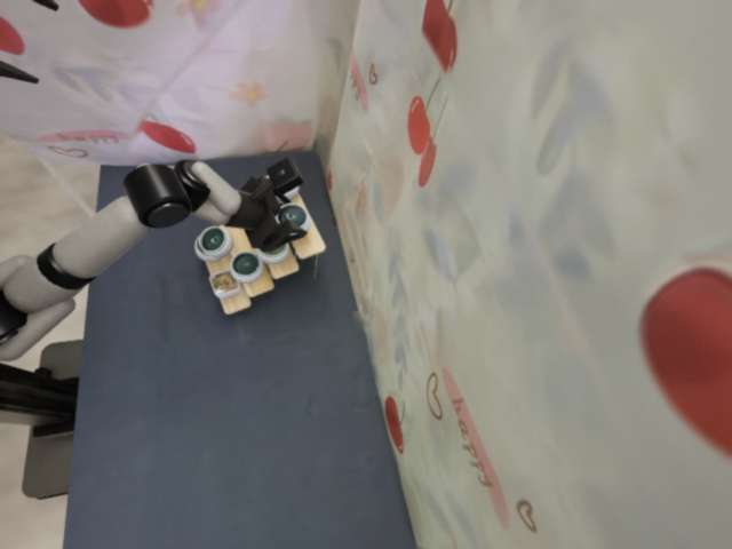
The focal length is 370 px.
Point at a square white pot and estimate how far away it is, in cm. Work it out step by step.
Pixel: (225, 284)
Endpoints: (221, 272), (229, 298)
Size in pixels = √((229 - 221)² + (298 - 272)²) = 27 px
True size ≈ 5.7 cm
Distance from the camera = focal length × true size / size in pixels = 370 × 5.7 / 27 = 78.1 cm
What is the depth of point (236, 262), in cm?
74.8
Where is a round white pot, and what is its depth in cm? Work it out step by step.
Pixel: (243, 264)
Endpoints: (234, 255), (257, 278)
Size in pixels = √((257 - 234)² + (278 - 255)²) = 33 px
True size ≈ 6.6 cm
Distance from the camera = focal length × true size / size in pixels = 370 × 6.6 / 33 = 74.0 cm
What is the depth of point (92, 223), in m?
0.464
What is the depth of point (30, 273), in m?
0.472
